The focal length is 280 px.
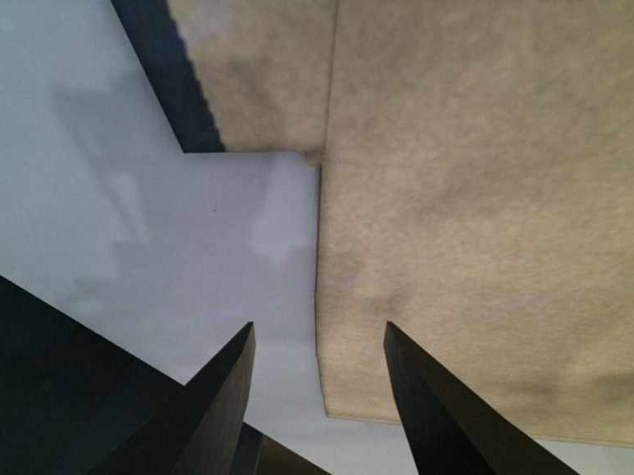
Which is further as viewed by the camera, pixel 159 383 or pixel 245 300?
pixel 159 383

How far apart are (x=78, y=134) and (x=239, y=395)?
10.8 centimetres

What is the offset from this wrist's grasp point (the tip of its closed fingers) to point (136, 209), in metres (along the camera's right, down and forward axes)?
(-0.083, -0.045, 0.033)

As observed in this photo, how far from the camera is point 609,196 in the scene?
0.09 meters

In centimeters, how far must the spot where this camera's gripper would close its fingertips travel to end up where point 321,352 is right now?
11.5

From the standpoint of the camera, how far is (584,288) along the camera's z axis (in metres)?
0.13

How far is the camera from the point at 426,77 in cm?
7.5

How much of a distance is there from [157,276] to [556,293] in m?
0.20

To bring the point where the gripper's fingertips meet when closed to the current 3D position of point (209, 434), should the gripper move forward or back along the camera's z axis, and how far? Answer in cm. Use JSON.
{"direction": "back", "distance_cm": 3.5}

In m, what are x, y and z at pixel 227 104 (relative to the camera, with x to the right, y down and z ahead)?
(-0.028, -0.040, 0.083)

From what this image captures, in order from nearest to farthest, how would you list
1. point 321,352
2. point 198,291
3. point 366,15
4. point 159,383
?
point 366,15 < point 198,291 < point 321,352 < point 159,383

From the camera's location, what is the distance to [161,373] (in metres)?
0.32

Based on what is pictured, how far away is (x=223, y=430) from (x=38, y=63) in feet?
0.40

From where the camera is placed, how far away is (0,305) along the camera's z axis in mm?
209

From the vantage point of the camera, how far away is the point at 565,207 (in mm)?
98

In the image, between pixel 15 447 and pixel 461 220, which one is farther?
pixel 15 447

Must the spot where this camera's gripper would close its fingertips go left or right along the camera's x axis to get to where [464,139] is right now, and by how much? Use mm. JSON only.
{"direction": "right", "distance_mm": 43}

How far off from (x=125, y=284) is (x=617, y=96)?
226 mm

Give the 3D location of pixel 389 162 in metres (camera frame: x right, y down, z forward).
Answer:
(0.023, -0.024, 0.093)

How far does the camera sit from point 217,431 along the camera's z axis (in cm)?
5.9

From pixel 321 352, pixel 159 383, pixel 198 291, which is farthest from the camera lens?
pixel 159 383

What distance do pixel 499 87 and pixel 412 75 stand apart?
0.90 inches

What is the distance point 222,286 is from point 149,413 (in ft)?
0.81

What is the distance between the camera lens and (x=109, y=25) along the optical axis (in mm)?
76

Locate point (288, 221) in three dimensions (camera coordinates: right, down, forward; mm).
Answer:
(-13, -7, 120)

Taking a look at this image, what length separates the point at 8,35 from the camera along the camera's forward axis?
0.260ft
